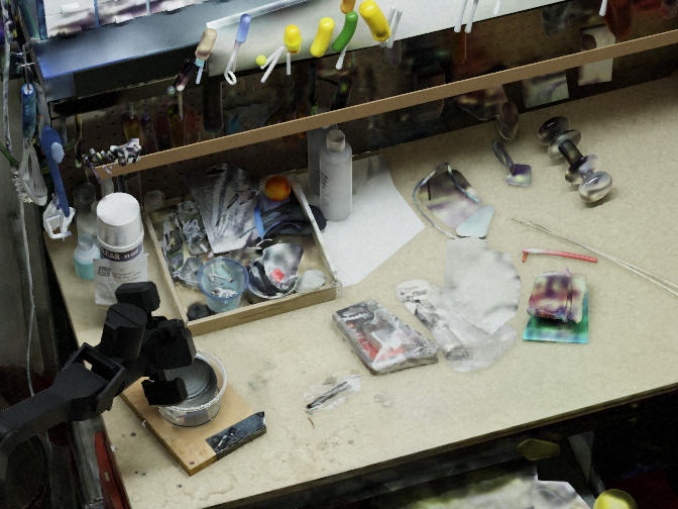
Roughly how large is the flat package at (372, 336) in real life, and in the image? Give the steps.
True span ≈ 15.1 cm
Opposite edges: (336, 311), (413, 366)
Span in pixels = √((413 - 336)² + (366 - 311)²) = 95 px
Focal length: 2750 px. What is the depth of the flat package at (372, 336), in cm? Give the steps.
Distance from the camera = focal length · true span / span in pixels = 2750 · 15.1 / 95 = 437.1 cm
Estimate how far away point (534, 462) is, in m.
4.21
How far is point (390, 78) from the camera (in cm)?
438.5
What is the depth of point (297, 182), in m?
4.39
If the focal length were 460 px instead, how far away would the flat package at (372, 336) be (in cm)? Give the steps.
Distance from the camera = focal length · true span / span in pixels = 460 · 15.1 / 95 = 73.1 cm
